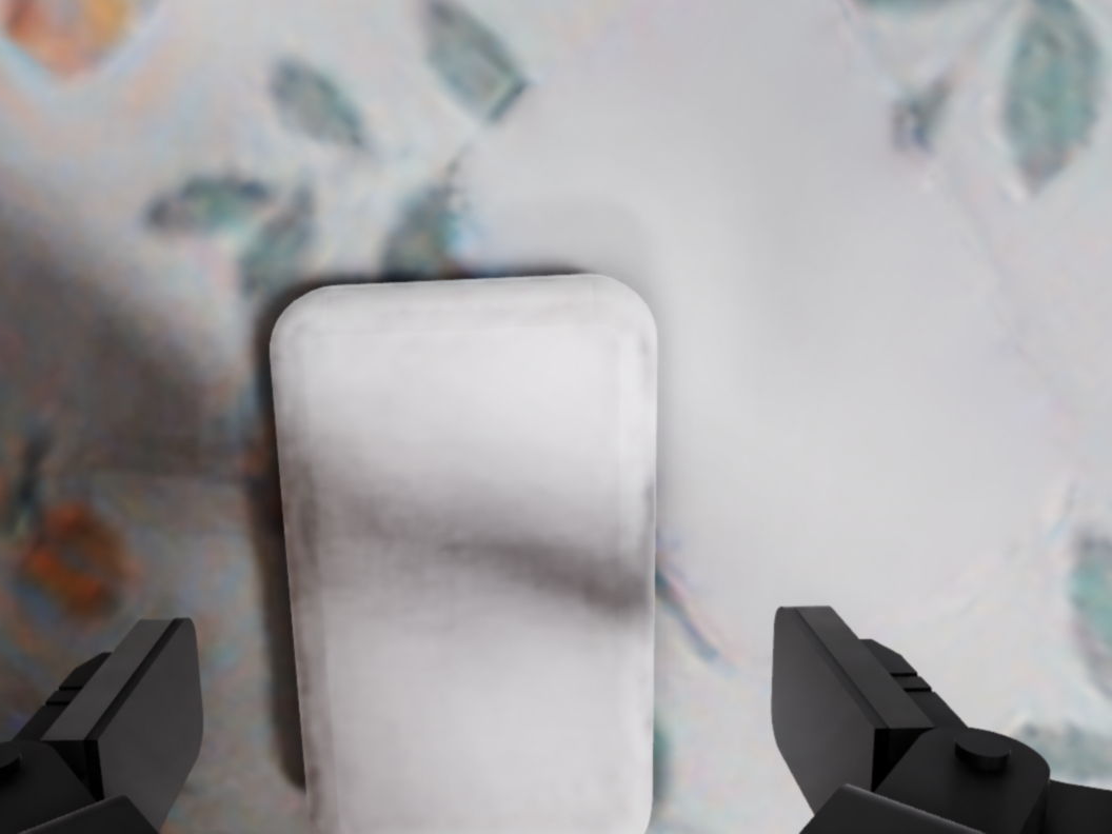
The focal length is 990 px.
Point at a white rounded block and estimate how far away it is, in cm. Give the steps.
Pixel: (485, 705)
Endpoints: (286, 553), (654, 553)
Span in pixels = 654 - 286 = 368 px
True span ~ 6.4 cm
Depth = focal length * true span / span in pixels = 990 * 6.4 / 368 = 17.2 cm
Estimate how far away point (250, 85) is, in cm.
17.6
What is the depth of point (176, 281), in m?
0.184
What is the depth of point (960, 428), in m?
0.184
